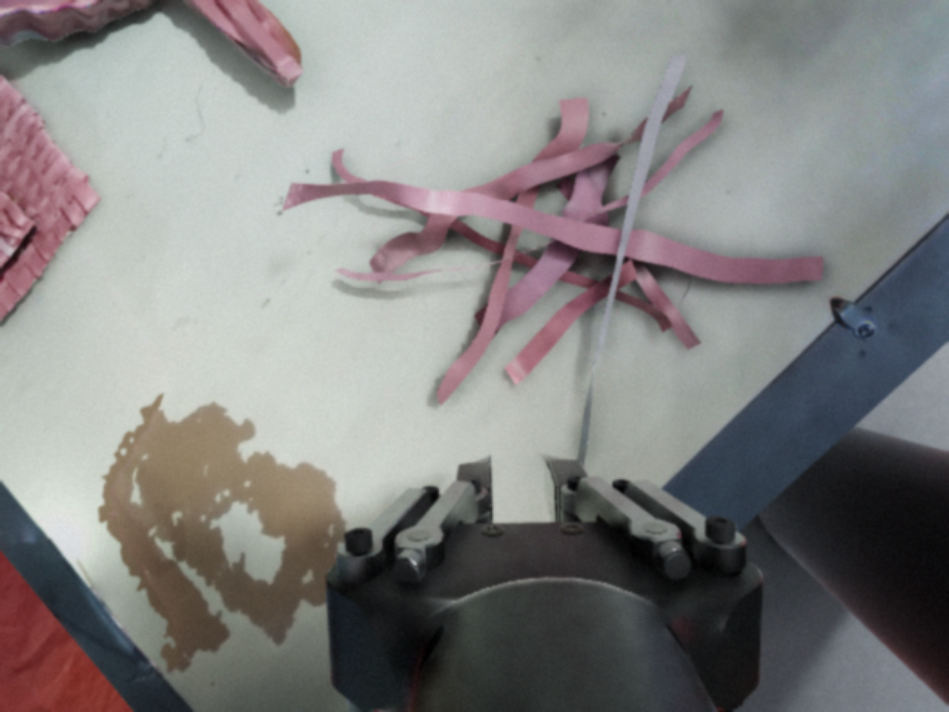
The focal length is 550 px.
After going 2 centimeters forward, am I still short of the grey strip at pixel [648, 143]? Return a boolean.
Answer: true
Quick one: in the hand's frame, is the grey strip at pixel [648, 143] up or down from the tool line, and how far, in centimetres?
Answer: 13.7 centimeters up
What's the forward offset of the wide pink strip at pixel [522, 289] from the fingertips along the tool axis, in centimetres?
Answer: 5.6 centimeters
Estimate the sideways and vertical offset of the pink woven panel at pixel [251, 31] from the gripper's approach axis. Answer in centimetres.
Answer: 13.5 centimeters left and 20.5 centimeters up
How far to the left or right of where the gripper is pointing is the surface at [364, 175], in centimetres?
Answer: 8.1 centimeters left
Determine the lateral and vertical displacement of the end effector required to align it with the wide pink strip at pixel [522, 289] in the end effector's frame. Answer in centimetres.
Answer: 0.6 centimeters right and 7.2 centimeters up
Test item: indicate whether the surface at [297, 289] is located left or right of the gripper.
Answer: left
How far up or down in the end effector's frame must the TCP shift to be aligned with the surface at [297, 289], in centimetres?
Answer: 7.2 centimeters up
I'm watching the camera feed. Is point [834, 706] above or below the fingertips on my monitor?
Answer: below
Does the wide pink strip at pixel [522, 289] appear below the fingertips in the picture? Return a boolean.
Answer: false
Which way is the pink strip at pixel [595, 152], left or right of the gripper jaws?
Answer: right
